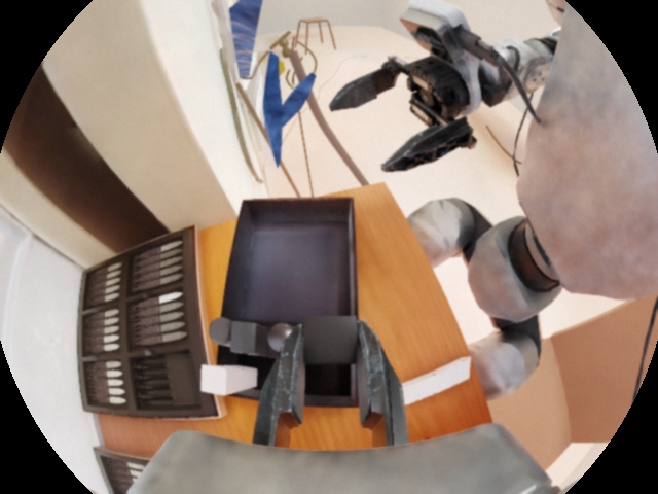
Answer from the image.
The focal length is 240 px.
Relative to the end effector, the knife at 157,328 falls on the left.
The along-axis distance from the fingertips to the knife at 157,328 works out to 4 cm.
